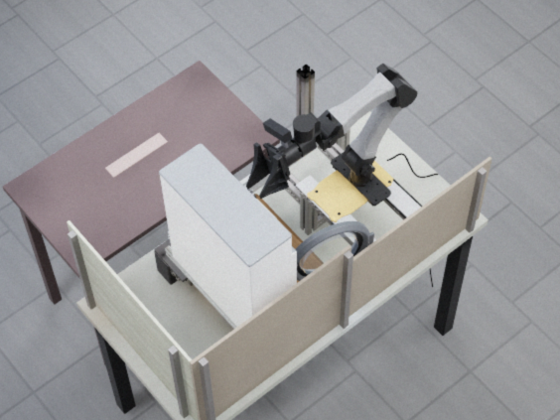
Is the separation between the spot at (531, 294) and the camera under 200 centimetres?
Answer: no
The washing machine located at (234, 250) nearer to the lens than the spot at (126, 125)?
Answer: yes
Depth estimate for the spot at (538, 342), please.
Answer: 462 centimetres
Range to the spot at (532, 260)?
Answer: 480 centimetres
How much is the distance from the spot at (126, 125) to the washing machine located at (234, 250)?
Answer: 110 centimetres
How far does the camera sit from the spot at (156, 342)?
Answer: 350 centimetres
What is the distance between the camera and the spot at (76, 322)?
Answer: 468 centimetres
